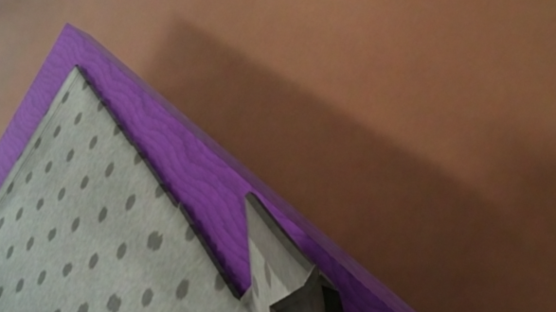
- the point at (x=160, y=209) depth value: 33.9 centimeters
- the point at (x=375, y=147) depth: 36.7 centimeters
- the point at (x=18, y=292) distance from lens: 42.0 centimeters
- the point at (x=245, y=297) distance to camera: 27.1 centimeters
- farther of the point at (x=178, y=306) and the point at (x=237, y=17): The point at (x=237, y=17)
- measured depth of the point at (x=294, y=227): 27.2 centimeters
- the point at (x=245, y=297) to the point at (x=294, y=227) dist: 3.2 centimeters
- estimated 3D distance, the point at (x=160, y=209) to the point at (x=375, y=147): 11.2 centimeters
